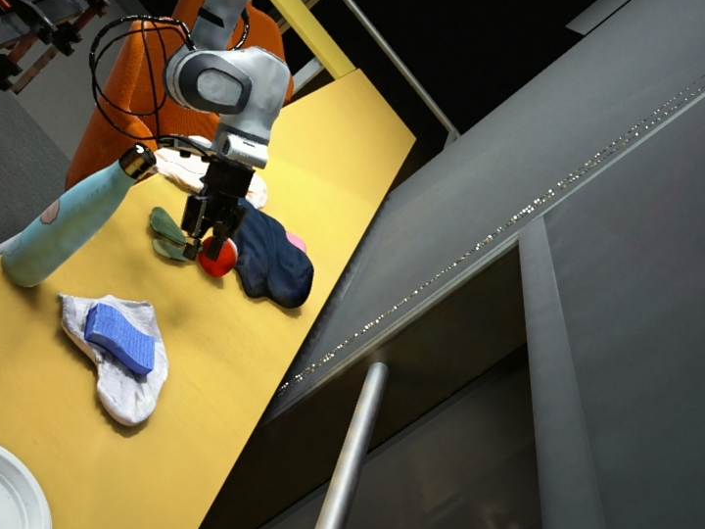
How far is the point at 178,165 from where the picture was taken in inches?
72.48

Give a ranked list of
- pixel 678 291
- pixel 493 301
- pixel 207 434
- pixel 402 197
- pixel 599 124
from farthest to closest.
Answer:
1. pixel 402 197
2. pixel 599 124
3. pixel 493 301
4. pixel 207 434
5. pixel 678 291

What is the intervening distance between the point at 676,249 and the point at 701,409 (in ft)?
1.09

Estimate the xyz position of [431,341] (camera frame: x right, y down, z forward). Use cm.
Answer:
(14.3, 13.9, 156.0)

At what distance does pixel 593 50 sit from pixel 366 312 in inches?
57.00

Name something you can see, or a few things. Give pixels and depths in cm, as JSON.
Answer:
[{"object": "blue sponge", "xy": [138, 357], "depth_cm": 123.2}, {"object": "light blue bottle", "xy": [56, 230], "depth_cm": 114.3}]

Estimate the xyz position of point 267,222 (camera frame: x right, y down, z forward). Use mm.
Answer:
(-180, -88, 1836)

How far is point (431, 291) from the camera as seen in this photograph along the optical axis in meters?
1.61

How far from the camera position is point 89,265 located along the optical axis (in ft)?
4.45

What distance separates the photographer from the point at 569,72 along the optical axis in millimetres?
2780

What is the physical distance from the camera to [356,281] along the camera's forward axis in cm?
231.4

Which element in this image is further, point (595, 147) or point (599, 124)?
point (599, 124)

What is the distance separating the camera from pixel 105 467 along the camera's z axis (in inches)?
43.45

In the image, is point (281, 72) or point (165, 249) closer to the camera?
point (281, 72)

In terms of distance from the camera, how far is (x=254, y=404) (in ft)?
4.90

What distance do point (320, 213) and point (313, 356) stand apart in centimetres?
64.2

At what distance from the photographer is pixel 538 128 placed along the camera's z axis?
2298 millimetres

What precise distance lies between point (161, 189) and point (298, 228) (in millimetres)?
546
